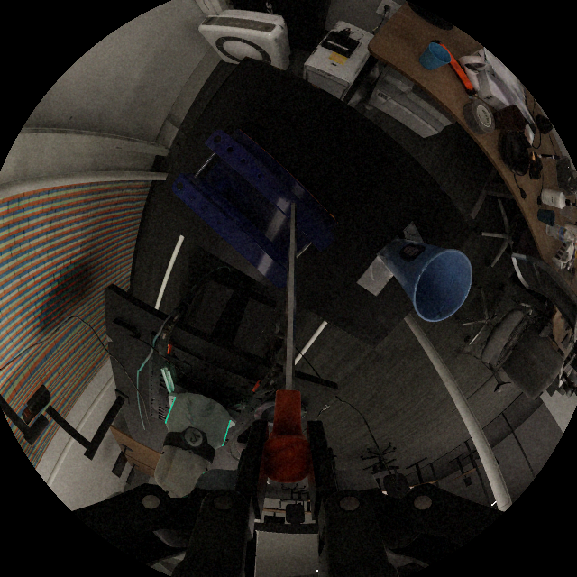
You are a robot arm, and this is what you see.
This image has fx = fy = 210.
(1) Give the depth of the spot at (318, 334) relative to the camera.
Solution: 159.2 cm
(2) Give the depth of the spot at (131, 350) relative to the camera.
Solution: 43.4 cm
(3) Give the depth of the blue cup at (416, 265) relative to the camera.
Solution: 21.0 cm
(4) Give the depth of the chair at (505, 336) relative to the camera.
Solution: 98.7 cm
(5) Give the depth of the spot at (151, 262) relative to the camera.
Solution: 138.1 cm
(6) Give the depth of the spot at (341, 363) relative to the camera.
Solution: 172.3 cm
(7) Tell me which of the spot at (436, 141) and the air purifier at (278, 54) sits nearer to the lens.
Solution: The air purifier at (278, 54)
